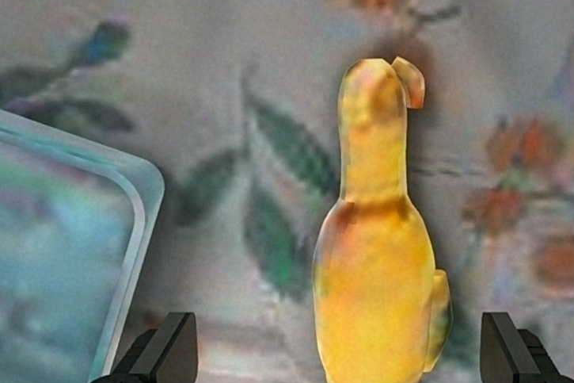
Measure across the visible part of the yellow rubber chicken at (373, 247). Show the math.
Physical size ≈ 3.9 cm
Edge pixels: (314, 252), (430, 243)
Size in pixels = sqrt((430 - 314)^2 + (252 - 243)^2) = 116 px
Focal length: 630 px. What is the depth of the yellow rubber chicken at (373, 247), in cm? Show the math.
Depth = focal length * physical size / size in pixels = 630 * 3.9 / 116 = 21.2 cm
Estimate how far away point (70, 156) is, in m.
0.183
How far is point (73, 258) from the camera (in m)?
0.230
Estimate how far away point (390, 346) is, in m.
0.200
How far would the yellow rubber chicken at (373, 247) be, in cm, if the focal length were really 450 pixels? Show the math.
Depth = focal length * physical size / size in pixels = 450 * 3.9 / 116 = 15.1 cm
